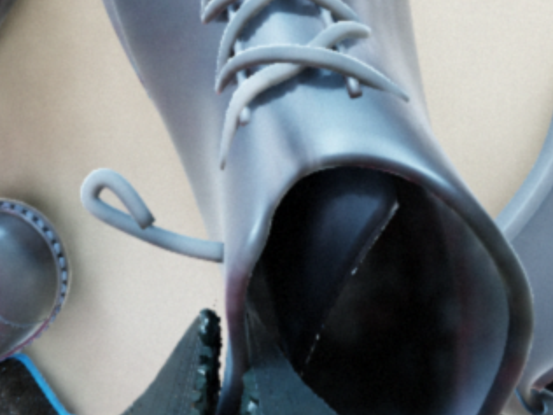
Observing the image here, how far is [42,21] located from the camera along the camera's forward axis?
19.8 cm

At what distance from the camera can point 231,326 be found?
0.196 feet

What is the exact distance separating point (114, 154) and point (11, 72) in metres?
0.067

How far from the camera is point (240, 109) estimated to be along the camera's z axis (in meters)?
0.073

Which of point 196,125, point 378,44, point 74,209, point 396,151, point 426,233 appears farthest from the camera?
point 74,209

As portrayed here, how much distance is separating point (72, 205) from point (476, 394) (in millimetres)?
216

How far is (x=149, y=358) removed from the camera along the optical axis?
0.268 metres

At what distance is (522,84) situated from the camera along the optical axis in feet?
0.753

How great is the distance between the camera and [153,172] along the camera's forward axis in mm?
228

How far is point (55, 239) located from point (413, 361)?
18.6cm

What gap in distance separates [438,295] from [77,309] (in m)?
0.213

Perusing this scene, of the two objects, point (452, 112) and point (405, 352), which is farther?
point (452, 112)

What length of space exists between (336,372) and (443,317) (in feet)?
0.183

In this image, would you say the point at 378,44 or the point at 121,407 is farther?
the point at 121,407

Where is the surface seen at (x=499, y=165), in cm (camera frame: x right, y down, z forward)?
(12.3, -2.3, 24.3)

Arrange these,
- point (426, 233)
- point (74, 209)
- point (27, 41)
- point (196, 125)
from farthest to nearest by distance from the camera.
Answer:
point (74, 209) → point (27, 41) → point (426, 233) → point (196, 125)

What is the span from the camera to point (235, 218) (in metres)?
0.061

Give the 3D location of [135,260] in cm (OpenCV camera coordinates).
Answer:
(-8.8, 3.2, 24.4)

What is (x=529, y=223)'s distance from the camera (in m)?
0.224

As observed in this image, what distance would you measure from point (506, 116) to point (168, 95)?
0.629ft

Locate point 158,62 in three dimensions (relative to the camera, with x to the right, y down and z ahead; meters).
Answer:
(-0.036, -0.044, 0.122)

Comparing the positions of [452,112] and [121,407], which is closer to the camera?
[452,112]

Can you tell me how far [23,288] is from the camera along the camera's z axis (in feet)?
0.651
